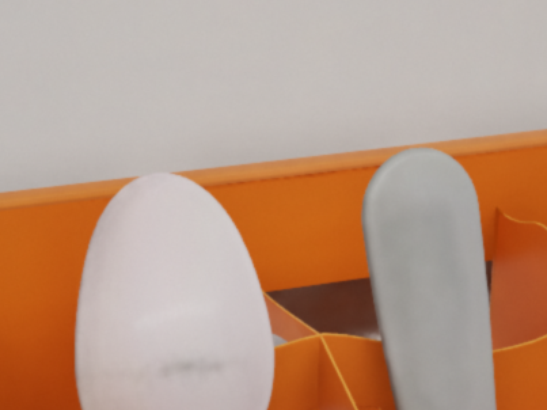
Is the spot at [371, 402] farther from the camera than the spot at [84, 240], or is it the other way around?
the spot at [84, 240]
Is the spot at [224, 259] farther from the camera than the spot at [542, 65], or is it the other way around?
the spot at [542, 65]
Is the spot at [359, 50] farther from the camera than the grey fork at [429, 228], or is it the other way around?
the spot at [359, 50]
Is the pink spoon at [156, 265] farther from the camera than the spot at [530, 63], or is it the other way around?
the spot at [530, 63]
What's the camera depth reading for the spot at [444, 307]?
25.3 cm
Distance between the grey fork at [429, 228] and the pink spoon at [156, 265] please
4.6 cm
